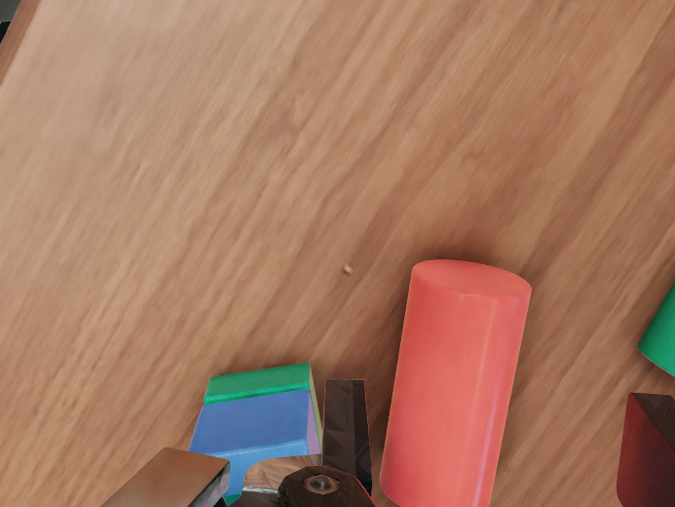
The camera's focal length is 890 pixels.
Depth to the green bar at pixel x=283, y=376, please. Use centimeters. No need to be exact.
24 centimetres

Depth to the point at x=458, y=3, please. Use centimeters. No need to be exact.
22 centimetres

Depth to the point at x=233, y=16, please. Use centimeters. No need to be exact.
22 centimetres

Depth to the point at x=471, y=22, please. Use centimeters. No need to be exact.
22 centimetres

